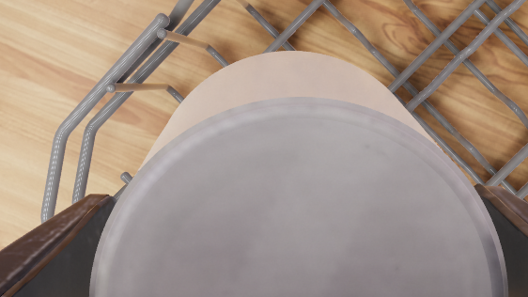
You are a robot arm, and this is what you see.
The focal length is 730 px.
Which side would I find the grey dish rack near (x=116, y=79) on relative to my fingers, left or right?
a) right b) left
b)
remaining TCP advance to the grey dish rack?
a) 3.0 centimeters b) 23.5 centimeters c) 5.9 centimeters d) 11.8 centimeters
d)
